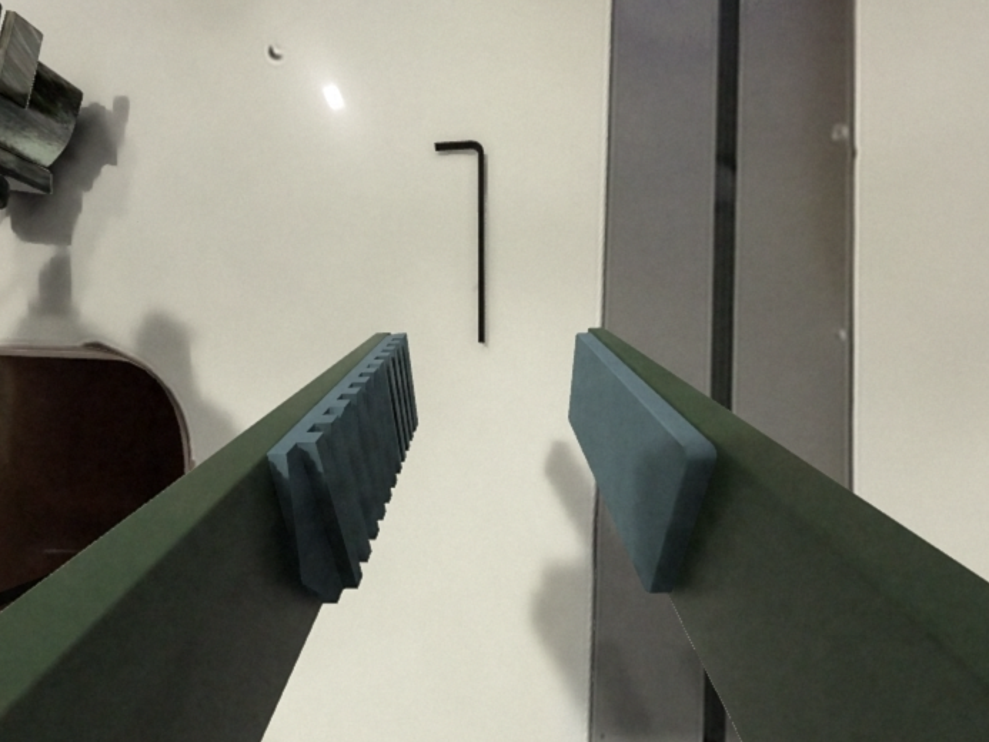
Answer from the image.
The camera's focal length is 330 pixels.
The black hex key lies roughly 12.2 centimetres from the fingertips.
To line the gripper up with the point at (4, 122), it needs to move 27.5 centimetres left.
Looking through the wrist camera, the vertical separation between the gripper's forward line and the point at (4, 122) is 9.1 centimetres up.
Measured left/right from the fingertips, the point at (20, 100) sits 26.1 centimetres left.
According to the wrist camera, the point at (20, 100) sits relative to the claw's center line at 10.0 centimetres up.
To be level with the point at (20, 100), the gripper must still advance 15.9 centimetres.
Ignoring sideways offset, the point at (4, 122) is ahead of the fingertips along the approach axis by 15.8 centimetres.
